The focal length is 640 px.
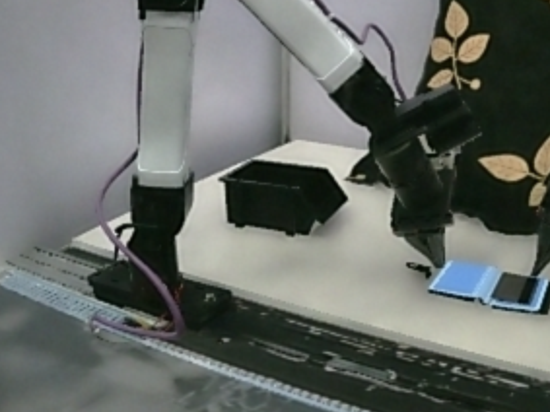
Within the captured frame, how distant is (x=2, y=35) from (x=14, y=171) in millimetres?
206

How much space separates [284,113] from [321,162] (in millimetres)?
209

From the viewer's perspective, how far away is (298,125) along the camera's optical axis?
1.56 m

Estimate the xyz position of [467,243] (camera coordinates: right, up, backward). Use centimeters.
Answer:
(29.7, -5.7, -96.3)

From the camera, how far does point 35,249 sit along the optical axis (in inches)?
39.37

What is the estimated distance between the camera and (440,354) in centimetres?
70.1

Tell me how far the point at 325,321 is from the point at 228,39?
0.75 meters

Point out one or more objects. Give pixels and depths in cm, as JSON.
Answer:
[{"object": "dark grey card", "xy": [521, 292], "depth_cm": 78.6}, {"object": "black open box", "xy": [247, 187], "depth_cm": 101.5}]

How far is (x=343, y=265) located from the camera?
0.90m

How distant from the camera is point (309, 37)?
2.191 ft

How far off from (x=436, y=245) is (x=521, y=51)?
41.8 cm

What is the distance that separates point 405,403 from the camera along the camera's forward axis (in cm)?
59.7

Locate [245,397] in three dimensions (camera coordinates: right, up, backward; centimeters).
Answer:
(-3.2, -18.8, -61.9)

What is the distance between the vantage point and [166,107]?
27.54 inches

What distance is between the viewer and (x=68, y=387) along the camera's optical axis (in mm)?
638
